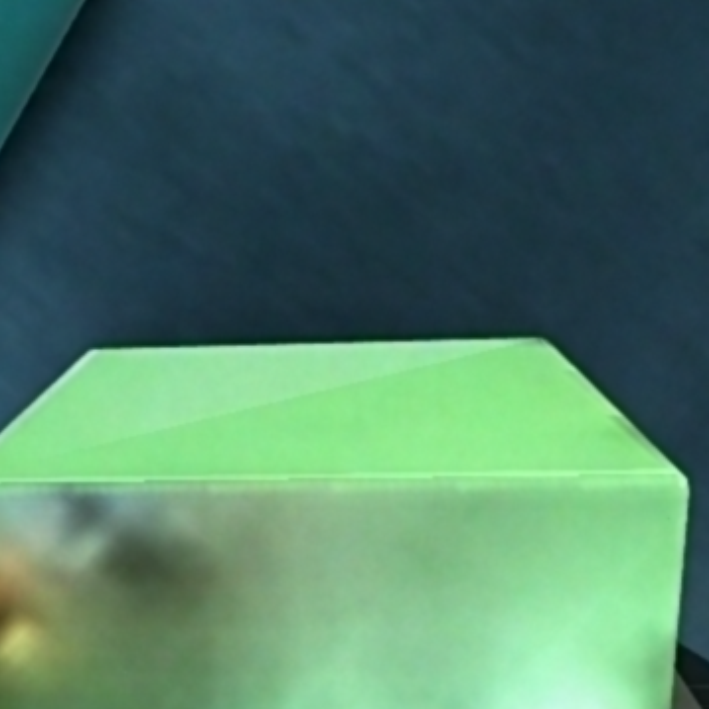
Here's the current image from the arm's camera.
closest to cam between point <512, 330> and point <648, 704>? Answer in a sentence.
Between point <512, 330> and point <648, 704>, the one more in the foreground is point <648, 704>.

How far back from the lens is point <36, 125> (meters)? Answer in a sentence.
In this image, the depth of point <36, 125> is roughly 0.200 m.

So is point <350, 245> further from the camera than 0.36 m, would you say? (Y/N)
N

